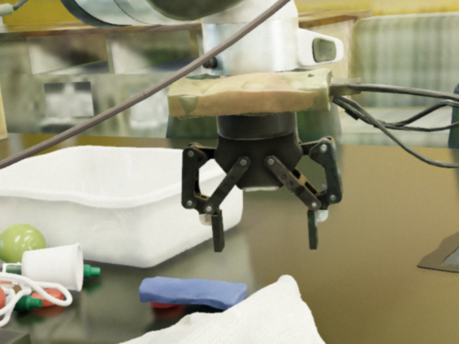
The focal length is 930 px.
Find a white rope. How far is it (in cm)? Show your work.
Pixel: (8, 312)
Edges: (2, 325), (10, 273)
Apparent size = sqrt((10 - 2)^2 + (325 - 273)^2) = 53 px
True size ≈ 5.9 cm
Distance from the camera = focal length * true size / apparent size = 930 * 5.9 / 53 = 103.5 cm
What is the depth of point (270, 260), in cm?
120.0
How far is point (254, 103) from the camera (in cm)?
76.0
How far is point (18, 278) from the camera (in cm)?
105.3
